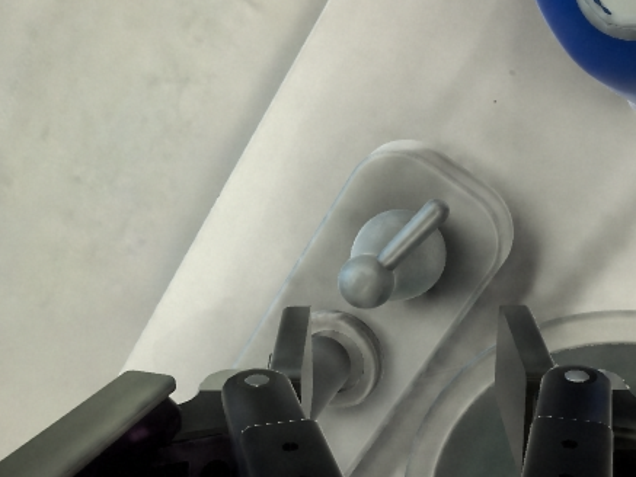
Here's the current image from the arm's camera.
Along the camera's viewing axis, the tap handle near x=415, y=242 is 258 millimetres out.
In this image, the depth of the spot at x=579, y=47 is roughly 200 millimetres.
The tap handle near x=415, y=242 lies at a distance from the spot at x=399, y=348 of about 68 millimetres.
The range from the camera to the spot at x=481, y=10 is 300 millimetres.
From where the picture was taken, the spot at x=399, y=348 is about 316 millimetres away.
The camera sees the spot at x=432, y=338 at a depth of 311 millimetres.
